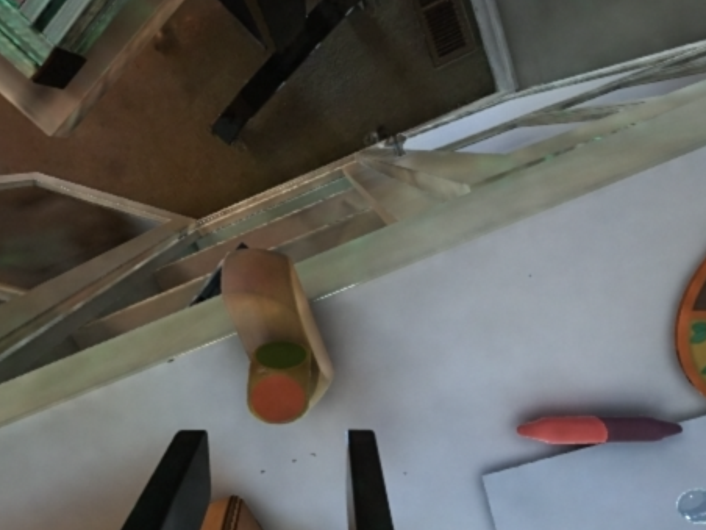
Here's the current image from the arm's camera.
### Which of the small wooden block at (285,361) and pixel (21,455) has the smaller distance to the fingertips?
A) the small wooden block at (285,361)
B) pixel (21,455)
A

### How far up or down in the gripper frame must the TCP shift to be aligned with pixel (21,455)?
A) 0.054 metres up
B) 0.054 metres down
B

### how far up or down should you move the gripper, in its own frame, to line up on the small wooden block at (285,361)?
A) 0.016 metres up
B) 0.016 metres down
A

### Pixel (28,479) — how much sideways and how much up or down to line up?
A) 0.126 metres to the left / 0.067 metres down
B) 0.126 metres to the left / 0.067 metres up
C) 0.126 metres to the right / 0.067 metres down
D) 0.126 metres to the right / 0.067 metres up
A

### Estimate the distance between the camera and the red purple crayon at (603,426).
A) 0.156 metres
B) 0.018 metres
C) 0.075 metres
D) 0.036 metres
A

